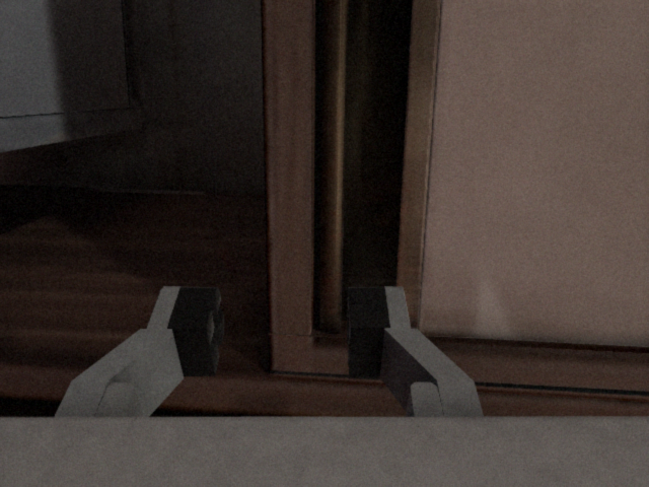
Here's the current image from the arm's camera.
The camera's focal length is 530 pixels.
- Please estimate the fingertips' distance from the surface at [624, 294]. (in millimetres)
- 124 mm
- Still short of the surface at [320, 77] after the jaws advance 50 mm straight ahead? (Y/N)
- Y
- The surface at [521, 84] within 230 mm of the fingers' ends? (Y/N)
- Y
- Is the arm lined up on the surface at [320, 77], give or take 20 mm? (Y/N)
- N
